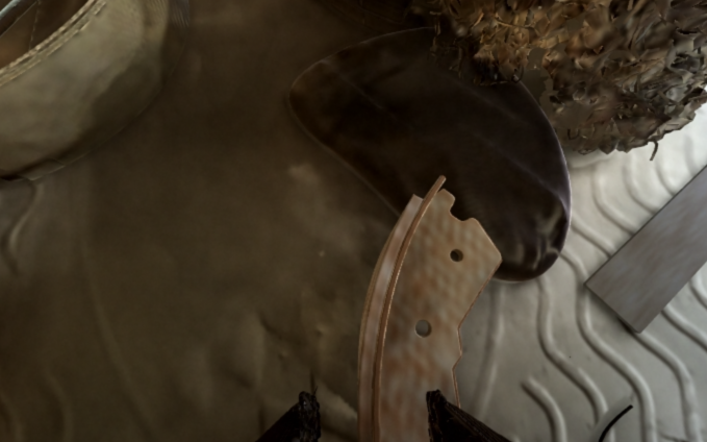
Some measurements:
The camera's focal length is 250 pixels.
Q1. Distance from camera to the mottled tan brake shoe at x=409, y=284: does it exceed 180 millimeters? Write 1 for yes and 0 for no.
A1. 0

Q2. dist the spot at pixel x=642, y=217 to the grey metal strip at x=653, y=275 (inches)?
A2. 1.2 inches

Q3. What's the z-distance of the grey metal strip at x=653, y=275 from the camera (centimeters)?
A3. 11.2 centimeters

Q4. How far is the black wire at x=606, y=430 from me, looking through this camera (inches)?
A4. 3.7 inches

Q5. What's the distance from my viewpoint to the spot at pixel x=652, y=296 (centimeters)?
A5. 10.9 centimeters

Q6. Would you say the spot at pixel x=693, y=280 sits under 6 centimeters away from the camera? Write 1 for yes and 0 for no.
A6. 0

